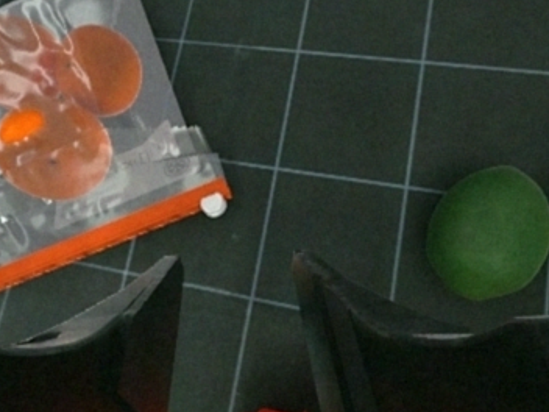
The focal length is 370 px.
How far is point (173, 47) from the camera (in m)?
0.349
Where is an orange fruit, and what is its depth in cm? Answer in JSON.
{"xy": [22, 127], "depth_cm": 26.0}
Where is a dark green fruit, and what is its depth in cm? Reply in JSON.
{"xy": [468, 234], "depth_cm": 22.6}
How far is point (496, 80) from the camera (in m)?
0.300
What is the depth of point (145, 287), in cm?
10.6
